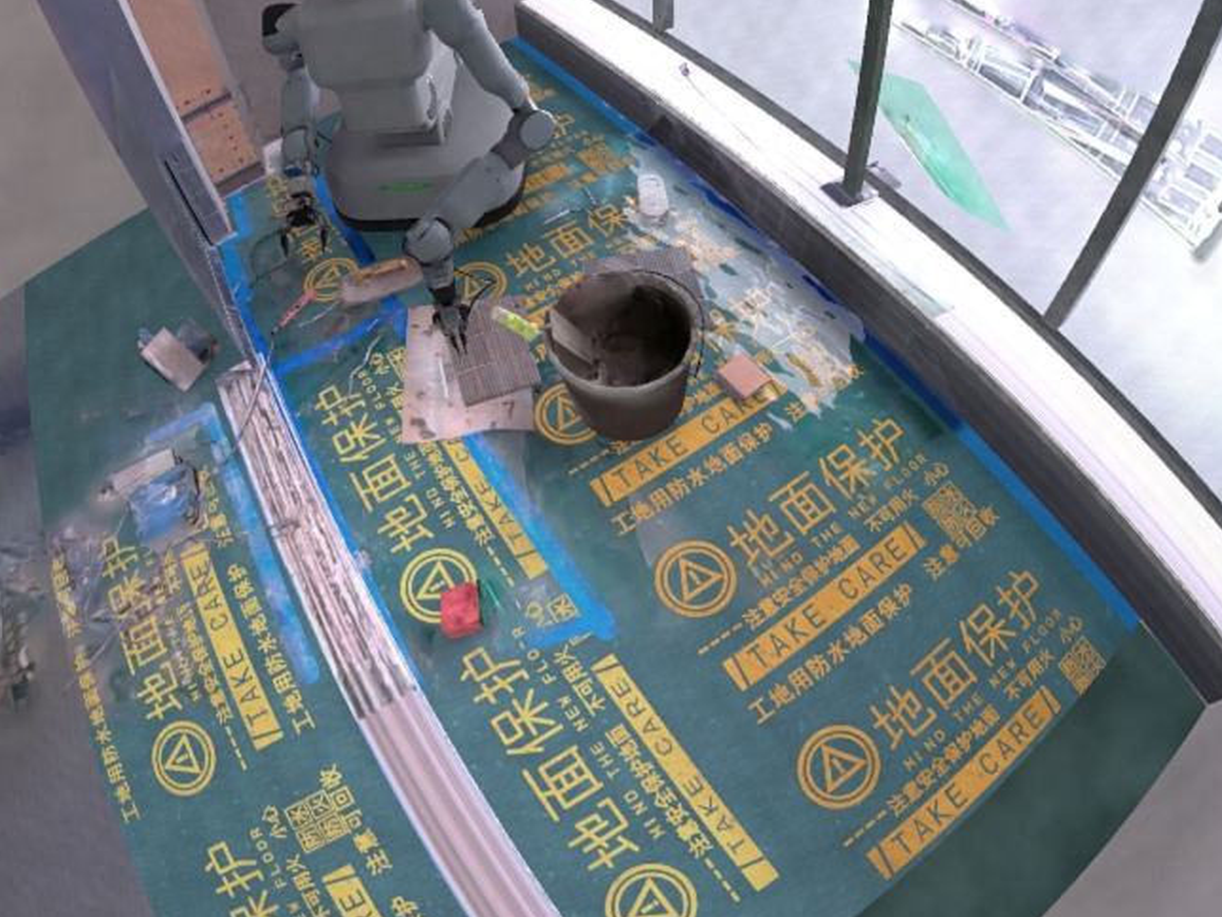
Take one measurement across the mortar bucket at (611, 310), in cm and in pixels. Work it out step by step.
Real size ≈ 38.3 cm
Edges: (603, 436), (637, 269)
Size in pixels = √((637 - 603)² + (436 - 269)²) = 170 px
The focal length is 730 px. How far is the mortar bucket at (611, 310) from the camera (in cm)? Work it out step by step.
Distance from the camera = focal length · real size / size in pixels = 730 · 38.3 / 170 = 164.5 cm
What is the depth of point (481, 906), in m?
1.104
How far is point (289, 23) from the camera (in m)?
1.474
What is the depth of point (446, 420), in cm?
172.9
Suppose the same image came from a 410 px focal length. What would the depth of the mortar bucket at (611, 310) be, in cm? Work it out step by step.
Distance from the camera = focal length · real size / size in pixels = 410 · 38.3 / 170 = 92.4 cm
